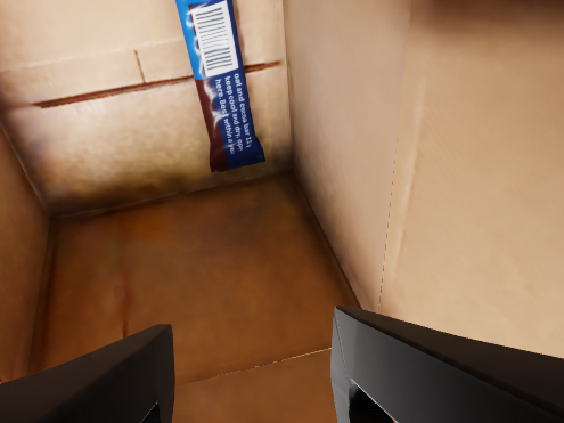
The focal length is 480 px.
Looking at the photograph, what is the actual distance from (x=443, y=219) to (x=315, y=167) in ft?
0.337

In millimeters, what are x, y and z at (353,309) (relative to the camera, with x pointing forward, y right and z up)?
(77, 11, -16)

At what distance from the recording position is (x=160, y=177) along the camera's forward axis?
249mm

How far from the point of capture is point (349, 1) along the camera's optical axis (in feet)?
0.455

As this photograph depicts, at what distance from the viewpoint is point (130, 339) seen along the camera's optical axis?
0.066 metres

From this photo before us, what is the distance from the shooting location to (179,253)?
225mm

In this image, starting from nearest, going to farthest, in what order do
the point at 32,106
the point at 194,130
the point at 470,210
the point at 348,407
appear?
the point at 348,407 < the point at 470,210 < the point at 32,106 < the point at 194,130

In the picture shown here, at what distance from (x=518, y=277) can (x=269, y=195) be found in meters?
0.159

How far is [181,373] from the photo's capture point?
177 mm

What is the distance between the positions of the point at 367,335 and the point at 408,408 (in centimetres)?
1.4

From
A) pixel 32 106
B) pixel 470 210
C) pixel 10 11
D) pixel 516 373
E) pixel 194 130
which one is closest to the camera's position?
pixel 516 373

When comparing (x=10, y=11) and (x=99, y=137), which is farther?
(x=99, y=137)

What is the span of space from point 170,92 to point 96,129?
0.039 meters

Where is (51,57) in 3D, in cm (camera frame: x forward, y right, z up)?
(19.7, -9.7, 6.5)

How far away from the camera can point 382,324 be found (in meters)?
0.061

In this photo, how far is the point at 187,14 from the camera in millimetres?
192

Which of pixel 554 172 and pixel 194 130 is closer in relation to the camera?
pixel 554 172

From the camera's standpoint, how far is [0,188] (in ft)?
0.634

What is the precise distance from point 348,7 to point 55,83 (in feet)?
0.440

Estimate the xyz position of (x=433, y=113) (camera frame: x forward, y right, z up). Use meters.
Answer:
(0.112, 0.034, 0.022)

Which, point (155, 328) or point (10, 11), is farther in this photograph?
point (10, 11)

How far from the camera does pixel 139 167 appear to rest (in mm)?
242

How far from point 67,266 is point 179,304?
63 mm
